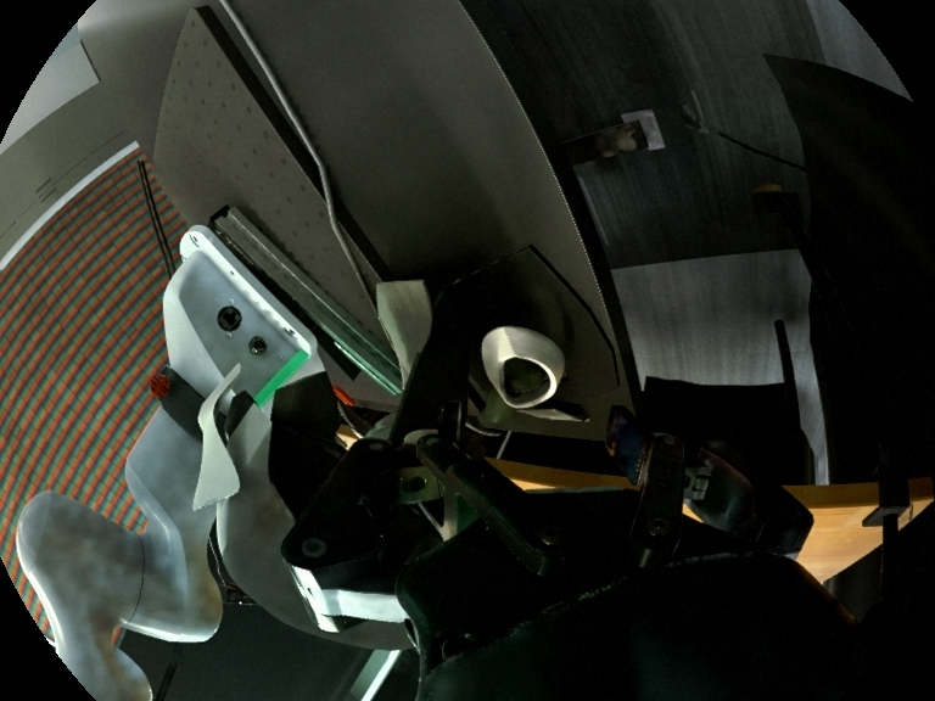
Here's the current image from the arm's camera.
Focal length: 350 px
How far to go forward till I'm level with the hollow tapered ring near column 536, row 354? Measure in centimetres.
3.0 cm
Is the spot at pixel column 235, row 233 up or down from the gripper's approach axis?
up
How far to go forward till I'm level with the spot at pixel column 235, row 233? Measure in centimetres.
12.3 cm
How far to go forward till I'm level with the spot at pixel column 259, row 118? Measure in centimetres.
5.2 cm
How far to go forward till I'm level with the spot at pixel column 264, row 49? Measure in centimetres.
2.7 cm
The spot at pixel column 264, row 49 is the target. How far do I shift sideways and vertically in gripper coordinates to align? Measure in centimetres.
16.5 cm left, then 22.9 cm up
